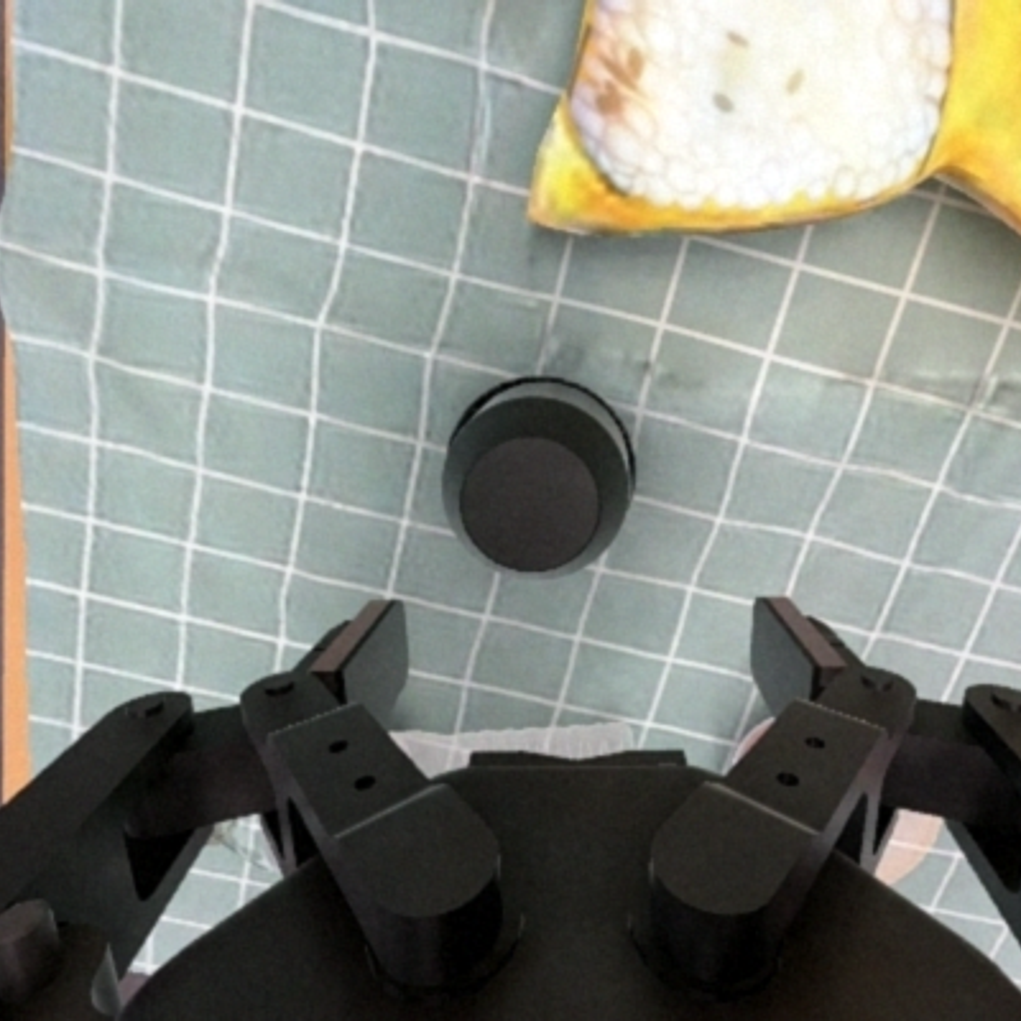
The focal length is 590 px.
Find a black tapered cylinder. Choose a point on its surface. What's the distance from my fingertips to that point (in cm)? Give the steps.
Where the fingertips would meet: pixel (579, 625), depth ≈ 15.2 cm
Black tapered cylinder: pixel (539, 521), depth ≈ 20.5 cm
Ahead = object depth - fingertip depth = 20.5 - 15.2 = 5.3 cm
Right of the fingertips ≈ -1.4 cm
Down from the fingertips ≈ -2.5 cm
Straight-line distance = sqrt(ahead^2 + right^2 + down^2) = sqrt(5.3^2 + (-1.4)^2 + (-2.5)^2) = 6.0 cm
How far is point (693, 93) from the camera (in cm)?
19.9
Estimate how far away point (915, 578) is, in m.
0.287
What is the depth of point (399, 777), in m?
0.071
